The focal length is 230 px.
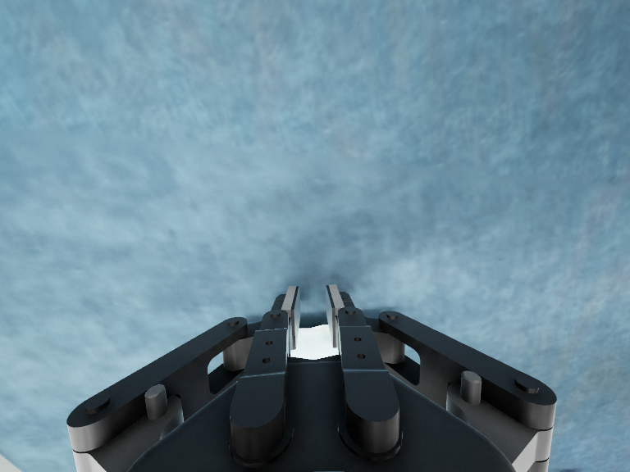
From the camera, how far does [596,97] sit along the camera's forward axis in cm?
12.8

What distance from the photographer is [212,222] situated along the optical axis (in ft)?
0.46

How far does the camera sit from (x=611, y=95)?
0.420 feet

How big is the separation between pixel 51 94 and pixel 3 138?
0.04m

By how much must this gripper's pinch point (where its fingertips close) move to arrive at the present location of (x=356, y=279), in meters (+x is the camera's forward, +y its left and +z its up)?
(0.010, -0.030, 0.014)

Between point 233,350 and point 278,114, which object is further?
point 278,114

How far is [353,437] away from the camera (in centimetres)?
5.1

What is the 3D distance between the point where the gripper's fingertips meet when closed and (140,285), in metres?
0.11

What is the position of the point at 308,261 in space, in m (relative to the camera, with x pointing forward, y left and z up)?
(0.154, 0.005, -0.017)

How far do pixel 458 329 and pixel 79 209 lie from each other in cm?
26.4

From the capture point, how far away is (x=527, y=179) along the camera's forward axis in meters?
0.14

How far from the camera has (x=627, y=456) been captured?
0.26 m

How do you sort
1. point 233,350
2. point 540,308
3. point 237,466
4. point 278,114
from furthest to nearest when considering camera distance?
1. point 540,308
2. point 278,114
3. point 233,350
4. point 237,466

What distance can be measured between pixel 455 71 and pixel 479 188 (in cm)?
6.6

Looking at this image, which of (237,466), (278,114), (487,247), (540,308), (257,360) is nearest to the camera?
(237,466)

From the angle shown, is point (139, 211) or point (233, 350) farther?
point (139, 211)

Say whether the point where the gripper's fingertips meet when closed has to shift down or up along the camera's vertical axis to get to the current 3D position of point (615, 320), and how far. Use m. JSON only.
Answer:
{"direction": "down", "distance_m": 0.024}

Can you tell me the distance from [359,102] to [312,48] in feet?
0.11

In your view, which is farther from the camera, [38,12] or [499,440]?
[38,12]

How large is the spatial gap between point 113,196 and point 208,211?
0.172 feet

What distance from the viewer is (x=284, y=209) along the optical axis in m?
0.14

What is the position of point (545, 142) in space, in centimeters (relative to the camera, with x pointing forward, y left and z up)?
(13.5, -13.2, 5.4)

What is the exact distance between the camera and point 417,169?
0.14 m

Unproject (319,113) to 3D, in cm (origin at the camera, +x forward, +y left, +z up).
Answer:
(12.4, -0.2, 6.5)

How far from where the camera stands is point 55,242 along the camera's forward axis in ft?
0.46

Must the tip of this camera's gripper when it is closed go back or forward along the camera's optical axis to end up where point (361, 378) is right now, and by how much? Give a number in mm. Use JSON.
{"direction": "back", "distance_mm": 90}

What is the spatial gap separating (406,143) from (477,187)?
5.3cm
